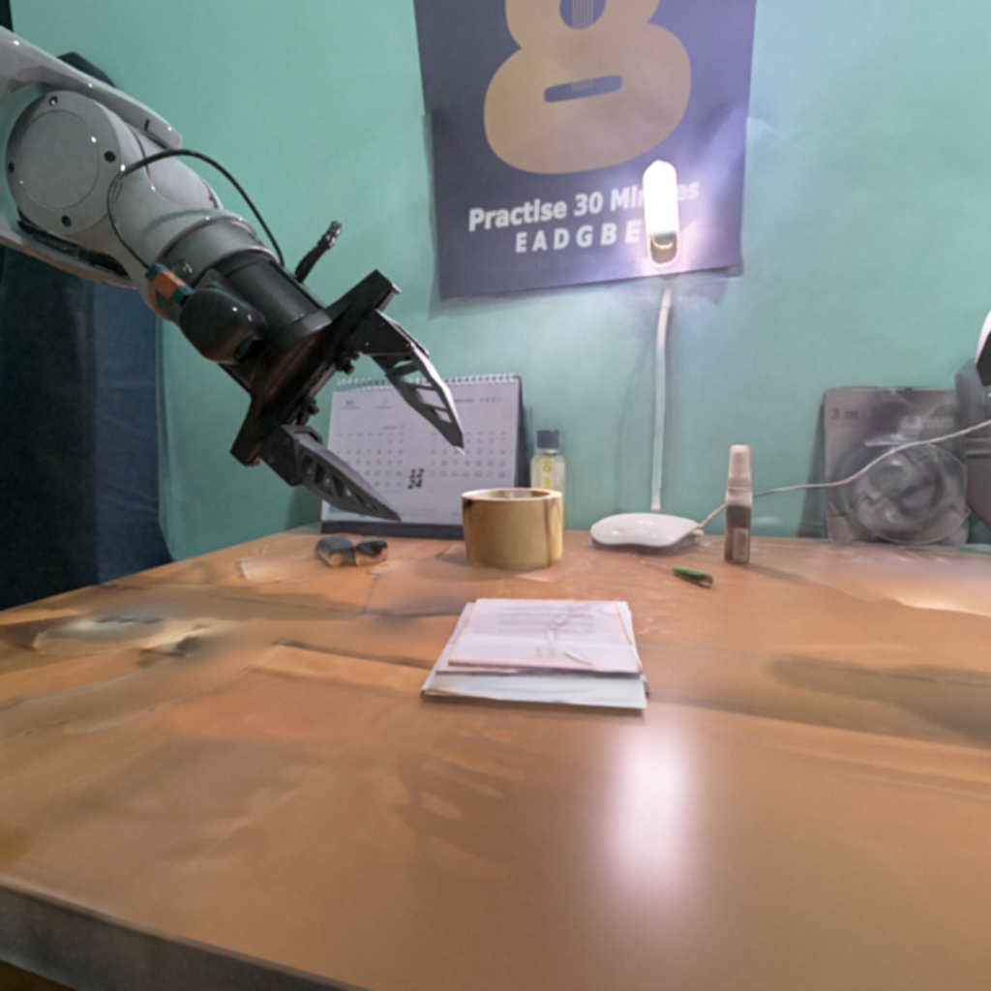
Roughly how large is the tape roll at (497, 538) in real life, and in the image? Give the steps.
True span: about 9.3 cm
Edge pixels: (463, 529), (562, 529)
Apparent span = 562 - 463 = 99 px
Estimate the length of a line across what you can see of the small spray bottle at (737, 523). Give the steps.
True span: about 7.0 cm
Edge pixels: (736, 564), (739, 487)
Apparent span = sqrt((739 - 736)^2 + (564 - 487)^2) = 77 px
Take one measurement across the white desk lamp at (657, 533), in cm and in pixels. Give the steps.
True span: about 11.6 cm
Edge pixels: (590, 533), (703, 533)
Apparent span = 703 - 590 = 113 px
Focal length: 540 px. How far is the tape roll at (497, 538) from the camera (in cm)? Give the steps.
Depth = focal length * true span / apparent span = 540 * 9.3 / 99 = 50.7 cm
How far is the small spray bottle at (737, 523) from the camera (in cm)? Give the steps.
Depth = focal length * true span / apparent span = 540 * 7.0 / 77 = 49.1 cm
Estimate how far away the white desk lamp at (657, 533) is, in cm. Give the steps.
Depth = focal length * true span / apparent span = 540 * 11.6 / 113 = 55.4 cm
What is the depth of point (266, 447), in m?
0.335
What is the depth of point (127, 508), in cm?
71.9
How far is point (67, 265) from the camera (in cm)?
33.0
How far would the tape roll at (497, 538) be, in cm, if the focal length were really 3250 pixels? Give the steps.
Depth = focal length * true span / apparent span = 3250 * 9.3 / 99 = 305.3 cm
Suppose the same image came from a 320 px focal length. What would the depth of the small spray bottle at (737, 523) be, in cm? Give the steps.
Depth = focal length * true span / apparent span = 320 * 7.0 / 77 = 29.1 cm
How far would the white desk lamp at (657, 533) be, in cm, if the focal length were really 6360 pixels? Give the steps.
Depth = focal length * true span / apparent span = 6360 * 11.6 / 113 = 652.9 cm
